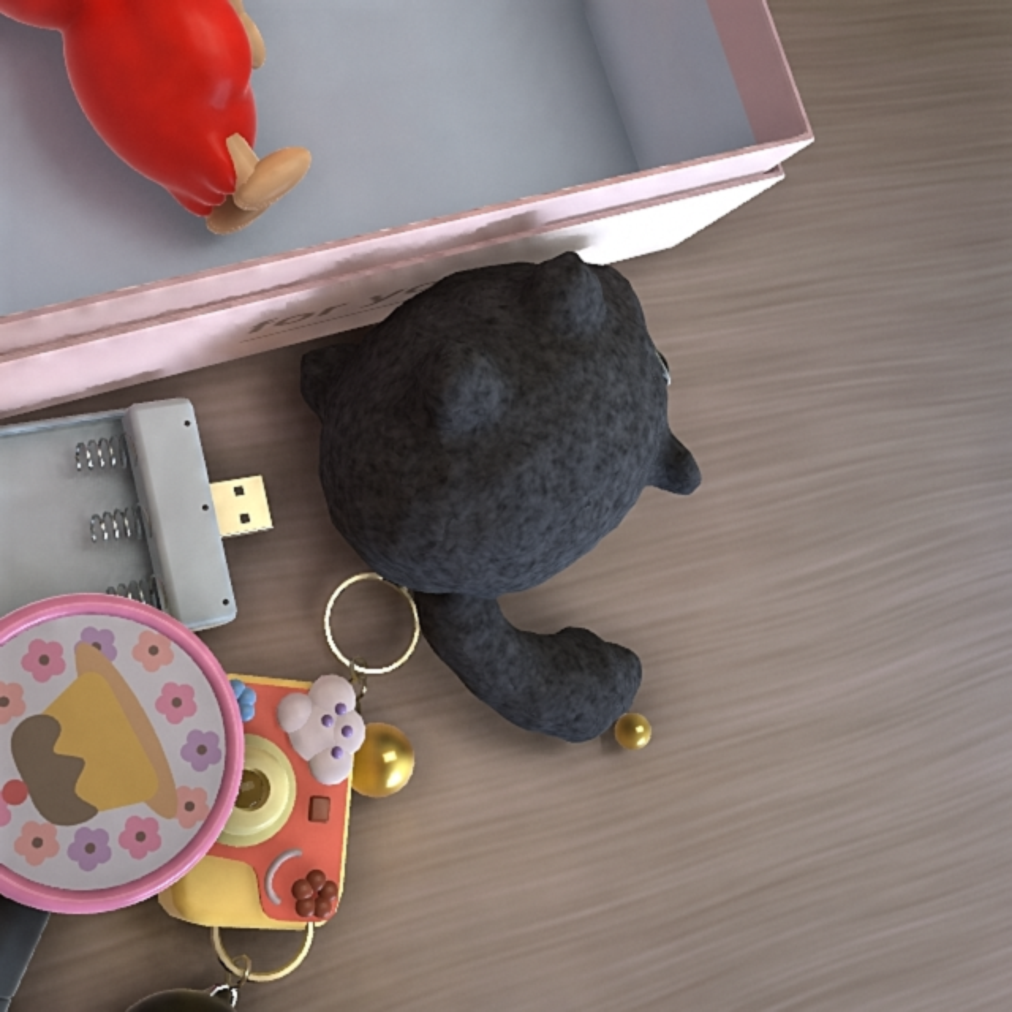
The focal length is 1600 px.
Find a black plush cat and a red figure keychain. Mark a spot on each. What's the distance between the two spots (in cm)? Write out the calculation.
Black plush cat: pixel (486, 473), depth ~ 30.9 cm
Red figure keychain: pixel (187, 73), depth ~ 31.3 cm
Offset across the image ~ 9.8 cm
Depth offset = 31.3 - 30.9 = 0.4 cm
Total distance = sqrt(offset across the image**2 + depth offset**2) = sqrt(9.8**2 + 0.4**2) = 9.8 cm
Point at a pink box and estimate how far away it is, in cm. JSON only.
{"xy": [83, 364], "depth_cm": 30.4}
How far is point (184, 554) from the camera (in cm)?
32.7
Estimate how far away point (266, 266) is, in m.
0.289
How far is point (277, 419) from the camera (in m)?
0.356
